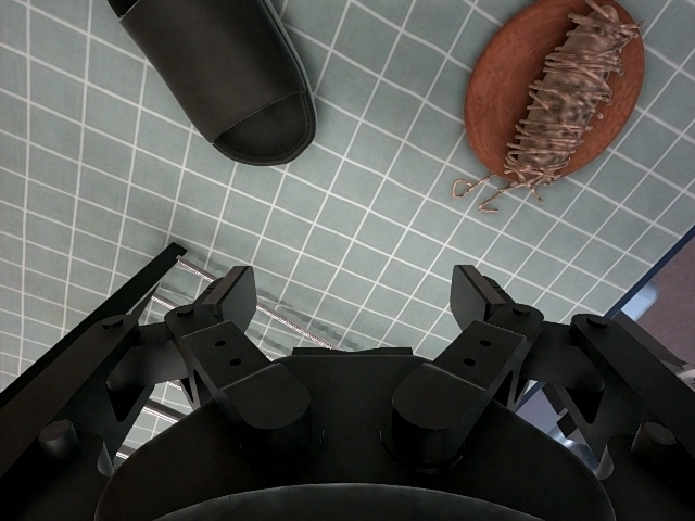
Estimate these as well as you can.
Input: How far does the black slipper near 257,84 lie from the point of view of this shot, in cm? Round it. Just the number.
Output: 26
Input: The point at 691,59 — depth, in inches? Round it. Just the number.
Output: 12
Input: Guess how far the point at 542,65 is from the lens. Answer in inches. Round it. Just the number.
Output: 12
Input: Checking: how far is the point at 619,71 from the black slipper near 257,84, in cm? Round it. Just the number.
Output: 29
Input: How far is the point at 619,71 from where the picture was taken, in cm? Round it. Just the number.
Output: 27
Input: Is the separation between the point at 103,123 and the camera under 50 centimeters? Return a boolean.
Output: true
